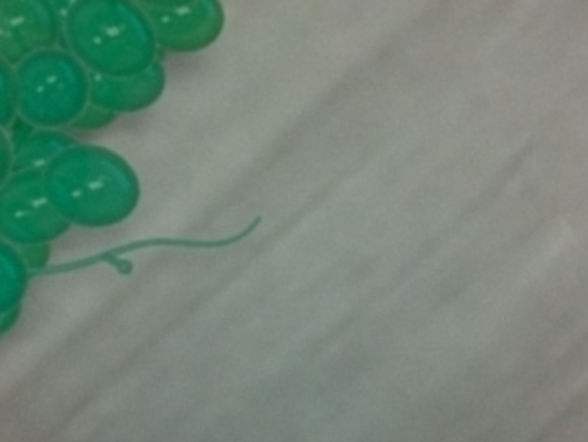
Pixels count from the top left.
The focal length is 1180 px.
### Give me the depth of the green grapes @ [89, 0].
Options: 23.6 cm | 47.0 cm
23.6 cm

### what depth is pixel [323, 336] at
Options: 18.0 cm | 28.5 cm
28.5 cm

### Where along the depth axis is pixel [282, 206], counting from the camera?
Options: 16.7 cm | 9.9 cm | 28.4 cm | 5.8 cm
28.4 cm

### For this image, determine the depth of pixel [560, 105].
Options: 28.5 cm | 46.7 cm | 17.4 cm
28.5 cm

### From this vantage point, how far off is pixel [325, 69]?
Options: 19.3 cm | 28.3 cm
28.3 cm

